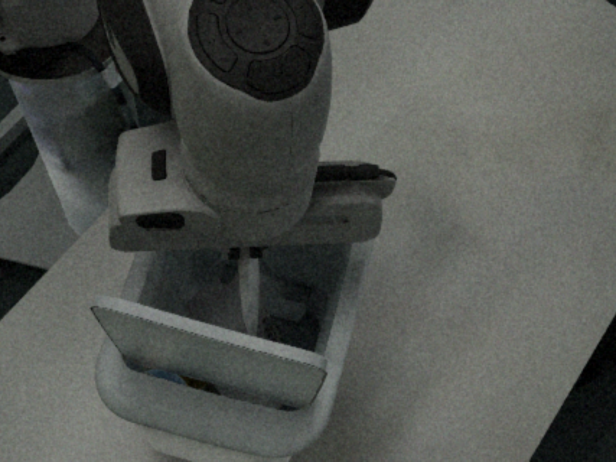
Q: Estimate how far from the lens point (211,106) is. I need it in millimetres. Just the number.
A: 430
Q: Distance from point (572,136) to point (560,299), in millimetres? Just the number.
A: 247
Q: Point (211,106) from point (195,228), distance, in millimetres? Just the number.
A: 144
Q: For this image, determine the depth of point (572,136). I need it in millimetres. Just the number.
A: 1190
